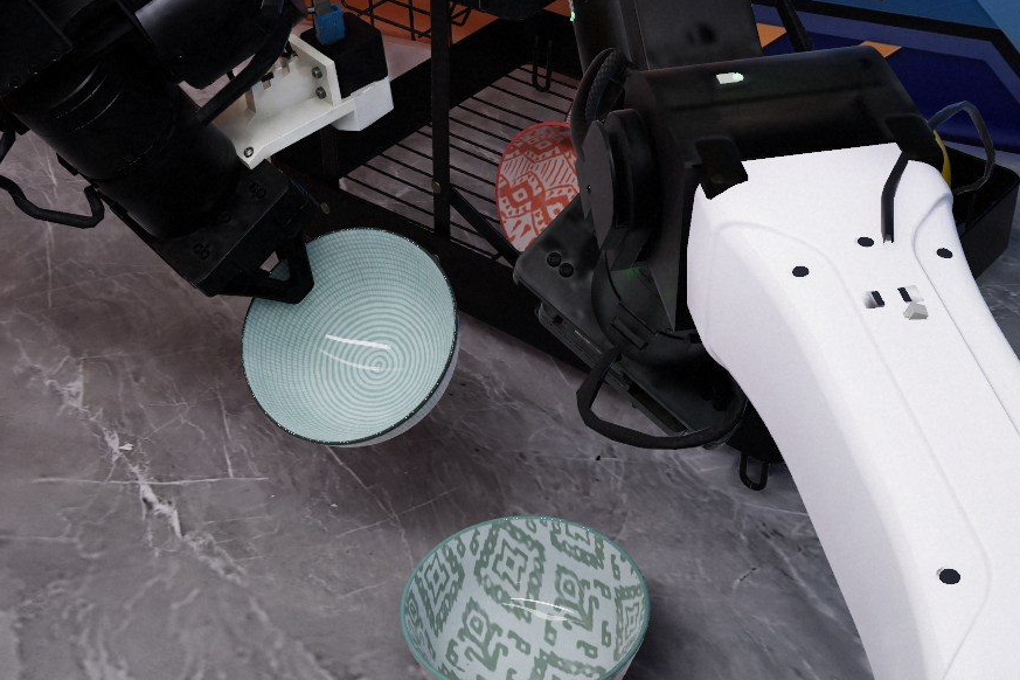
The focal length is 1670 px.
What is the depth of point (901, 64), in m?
1.241
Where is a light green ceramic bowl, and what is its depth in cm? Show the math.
Position in the image: (407, 323)
Opposite edges: (274, 424), (433, 258)
Size in pixels = √((433 - 274)² + (424 - 258)²) = 230 px
Actual size ≈ 11.3 cm
Depth = focal length · actual size / size in pixels = 1670 · 11.3 / 230 = 82.0 cm
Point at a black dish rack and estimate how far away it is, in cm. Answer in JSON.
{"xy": [522, 7], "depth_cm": 90.2}
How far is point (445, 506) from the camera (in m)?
0.934
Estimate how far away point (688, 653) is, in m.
0.840
